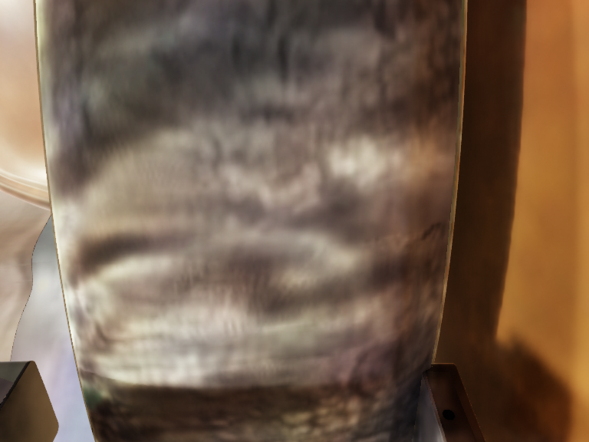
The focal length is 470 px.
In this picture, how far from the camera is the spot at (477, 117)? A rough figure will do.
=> Roughly 9 cm.
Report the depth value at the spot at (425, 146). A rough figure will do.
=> Somewhere near 7 cm.
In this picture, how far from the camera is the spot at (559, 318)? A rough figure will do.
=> Roughly 8 cm from the viewpoint.
